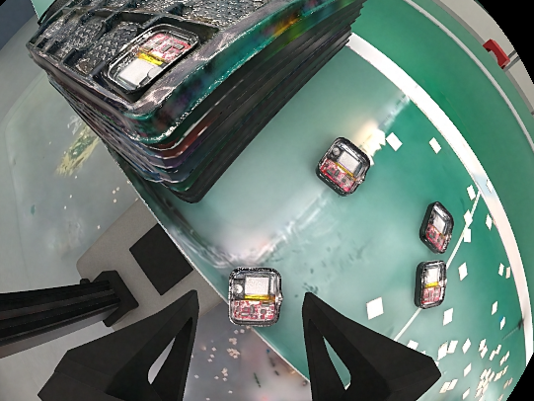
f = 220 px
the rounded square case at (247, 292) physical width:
3.9 cm
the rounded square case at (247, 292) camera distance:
15.7 cm
